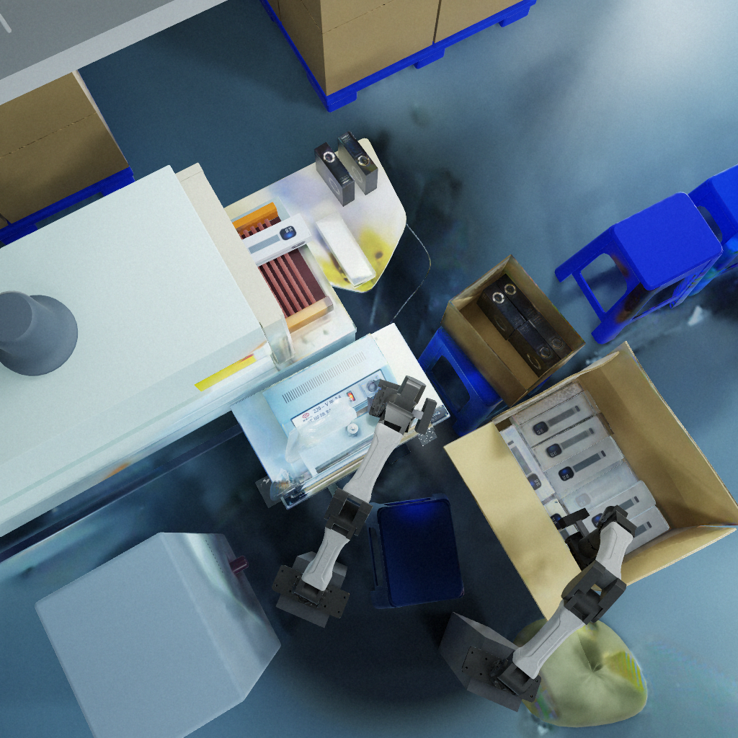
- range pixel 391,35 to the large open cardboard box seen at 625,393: 164cm
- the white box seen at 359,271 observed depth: 219cm
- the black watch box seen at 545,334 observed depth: 216cm
